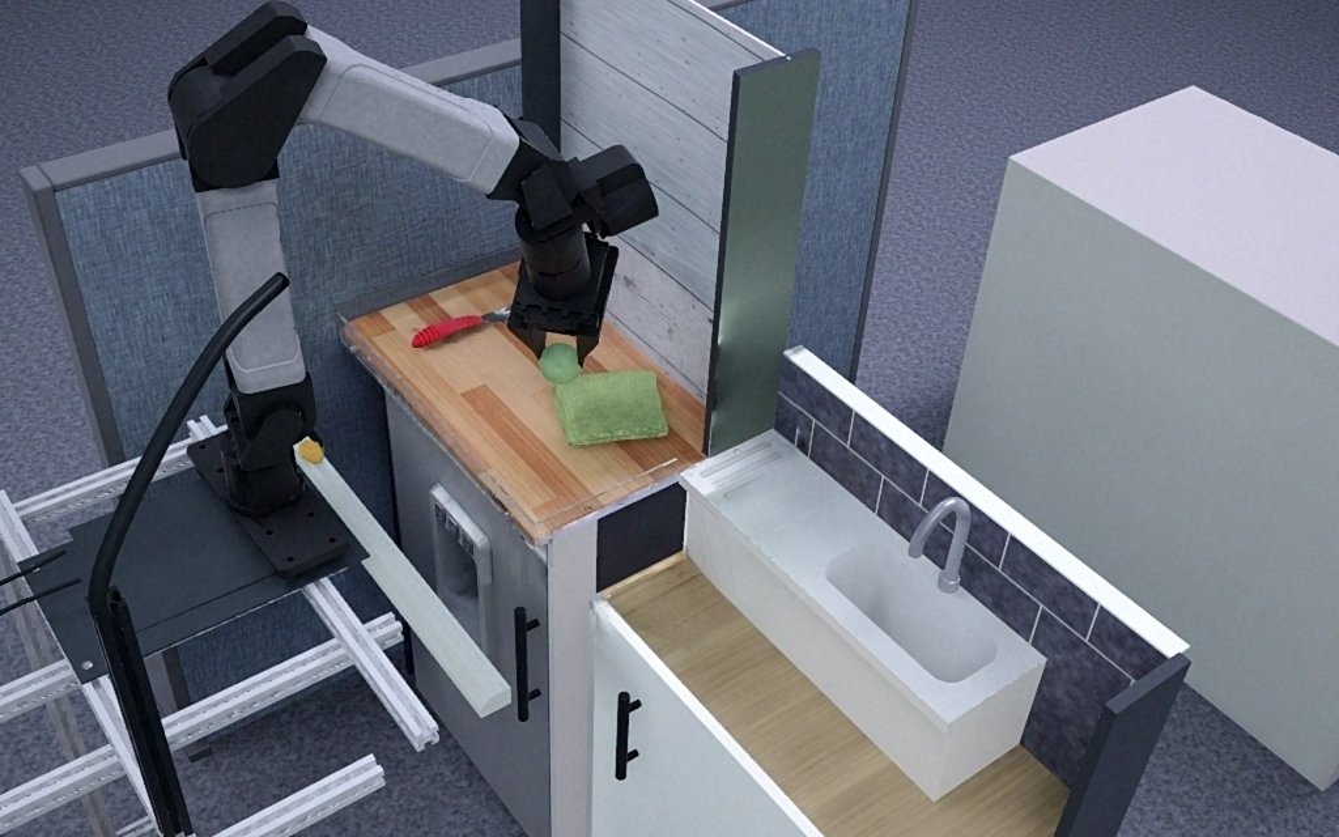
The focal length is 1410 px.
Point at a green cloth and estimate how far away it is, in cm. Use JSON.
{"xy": [591, 403], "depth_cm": 144.0}
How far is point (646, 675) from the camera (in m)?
1.358
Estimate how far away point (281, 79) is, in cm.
100.0
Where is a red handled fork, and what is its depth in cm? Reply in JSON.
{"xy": [417, 340], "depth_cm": 150.6}
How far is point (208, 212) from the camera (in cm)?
105.6
